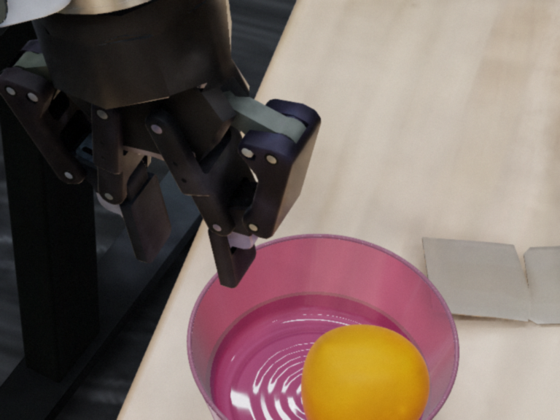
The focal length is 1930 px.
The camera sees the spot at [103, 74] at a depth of 70.4 centimeters.
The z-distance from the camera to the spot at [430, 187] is 96.0 centimeters.
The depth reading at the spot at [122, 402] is 205.4 centimeters.
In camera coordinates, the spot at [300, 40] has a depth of 101.9 centimeters.
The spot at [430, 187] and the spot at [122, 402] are 114.1 centimeters apart.
